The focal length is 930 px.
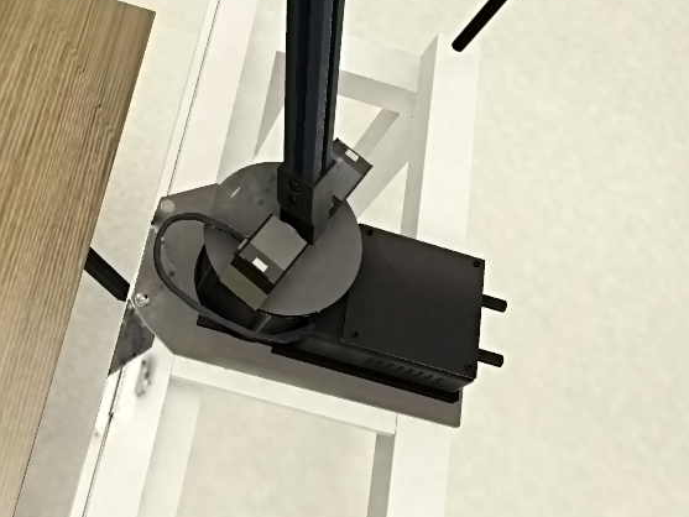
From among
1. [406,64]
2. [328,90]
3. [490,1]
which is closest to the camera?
[328,90]

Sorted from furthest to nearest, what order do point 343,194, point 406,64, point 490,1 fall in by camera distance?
1. point 406,64
2. point 490,1
3. point 343,194

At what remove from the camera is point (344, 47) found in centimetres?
82.3

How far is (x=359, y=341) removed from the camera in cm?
62.4

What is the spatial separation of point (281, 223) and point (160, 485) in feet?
0.715

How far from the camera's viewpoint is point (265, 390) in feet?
2.129

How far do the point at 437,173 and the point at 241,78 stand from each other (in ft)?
0.594

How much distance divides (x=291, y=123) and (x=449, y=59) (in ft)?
1.178

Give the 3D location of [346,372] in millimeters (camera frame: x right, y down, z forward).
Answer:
(1, 78, 664)

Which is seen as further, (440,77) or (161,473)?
(440,77)

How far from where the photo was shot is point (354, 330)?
0.623m

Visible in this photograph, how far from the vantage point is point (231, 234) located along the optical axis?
0.575 meters

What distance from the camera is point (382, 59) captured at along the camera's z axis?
0.831 m

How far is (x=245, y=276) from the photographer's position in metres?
0.544

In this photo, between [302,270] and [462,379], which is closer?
[302,270]

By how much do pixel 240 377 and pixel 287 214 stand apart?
145 millimetres

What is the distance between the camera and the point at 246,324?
2.062ft

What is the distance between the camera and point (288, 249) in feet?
1.771

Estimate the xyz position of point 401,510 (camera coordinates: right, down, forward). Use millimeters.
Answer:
(35, 164, 652)

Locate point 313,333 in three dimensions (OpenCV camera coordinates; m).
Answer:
(-0.020, 0.048, 0.619)

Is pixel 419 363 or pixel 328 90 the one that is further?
pixel 419 363

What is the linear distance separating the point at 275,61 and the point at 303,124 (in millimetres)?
347

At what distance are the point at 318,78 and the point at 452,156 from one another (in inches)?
13.49
